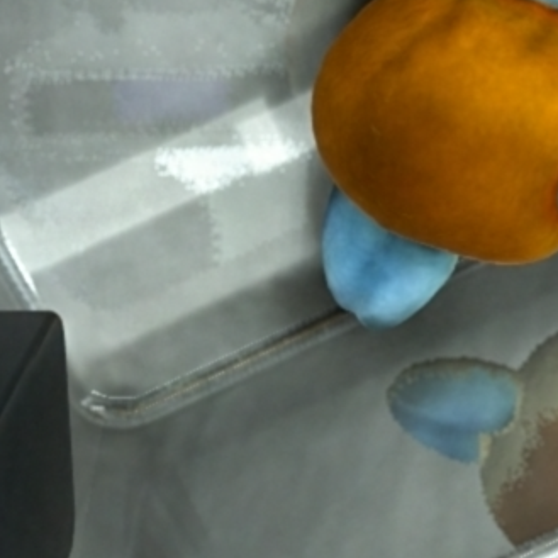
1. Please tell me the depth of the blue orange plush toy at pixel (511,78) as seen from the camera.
17.7 cm
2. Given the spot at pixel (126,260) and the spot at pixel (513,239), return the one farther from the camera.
the spot at pixel (126,260)
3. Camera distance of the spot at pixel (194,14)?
21.1 cm
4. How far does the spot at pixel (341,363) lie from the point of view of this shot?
22.4 cm
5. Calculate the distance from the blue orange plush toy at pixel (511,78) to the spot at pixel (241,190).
6.1 cm
